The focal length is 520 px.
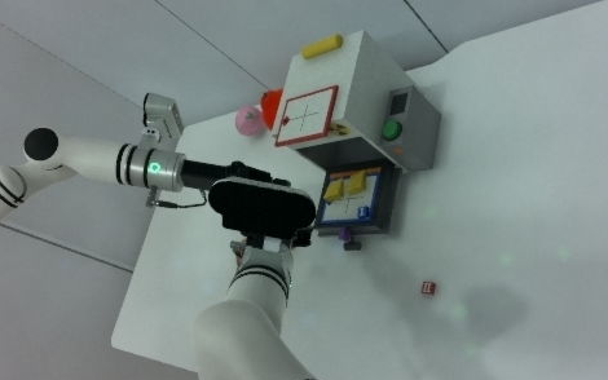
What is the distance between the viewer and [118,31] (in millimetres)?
1063

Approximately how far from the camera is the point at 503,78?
77.0cm

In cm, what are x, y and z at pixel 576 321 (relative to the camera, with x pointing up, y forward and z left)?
(-14.4, 56.6, -29.7)

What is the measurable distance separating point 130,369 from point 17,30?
0.860 m

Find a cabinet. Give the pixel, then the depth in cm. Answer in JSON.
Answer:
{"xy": [371, 137], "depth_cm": 74.5}

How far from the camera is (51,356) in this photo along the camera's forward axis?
1.181 m

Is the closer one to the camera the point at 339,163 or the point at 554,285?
the point at 554,285

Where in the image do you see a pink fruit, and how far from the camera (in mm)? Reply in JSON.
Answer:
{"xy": [247, 115], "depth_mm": 1107}

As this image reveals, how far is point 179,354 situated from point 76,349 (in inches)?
14.69

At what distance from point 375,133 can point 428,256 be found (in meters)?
0.190

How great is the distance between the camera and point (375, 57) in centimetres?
76.8

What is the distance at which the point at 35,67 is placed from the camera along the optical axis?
3.870 feet

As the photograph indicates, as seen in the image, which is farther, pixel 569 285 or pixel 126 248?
pixel 126 248

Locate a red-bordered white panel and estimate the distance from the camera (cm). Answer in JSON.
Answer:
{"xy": [314, 115], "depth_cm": 73.5}

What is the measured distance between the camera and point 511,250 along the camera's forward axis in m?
0.649

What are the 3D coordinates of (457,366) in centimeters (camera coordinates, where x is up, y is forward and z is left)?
(-21.8, 63.0, -18.9)

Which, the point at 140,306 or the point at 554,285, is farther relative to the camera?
the point at 140,306

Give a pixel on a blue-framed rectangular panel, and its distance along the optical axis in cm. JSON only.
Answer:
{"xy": [346, 206], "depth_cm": 80.7}

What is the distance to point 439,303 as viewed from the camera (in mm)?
683

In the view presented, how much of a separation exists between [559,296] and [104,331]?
1.061 meters

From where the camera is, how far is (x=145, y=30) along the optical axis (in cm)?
103.9
